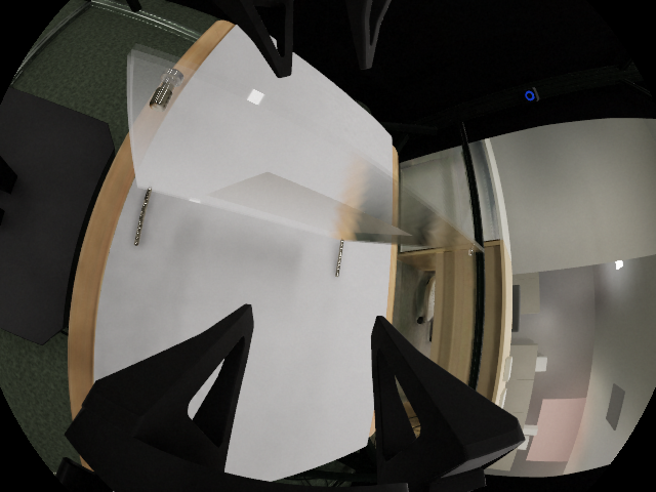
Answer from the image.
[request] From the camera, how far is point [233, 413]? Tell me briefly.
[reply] Estimated at 7.9 cm.
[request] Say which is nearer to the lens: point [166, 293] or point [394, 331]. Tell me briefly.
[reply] point [394, 331]
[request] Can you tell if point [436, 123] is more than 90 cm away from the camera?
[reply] yes
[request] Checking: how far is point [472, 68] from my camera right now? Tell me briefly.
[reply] 103.9 cm, roughly.
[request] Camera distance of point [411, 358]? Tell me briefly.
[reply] 6.8 cm.
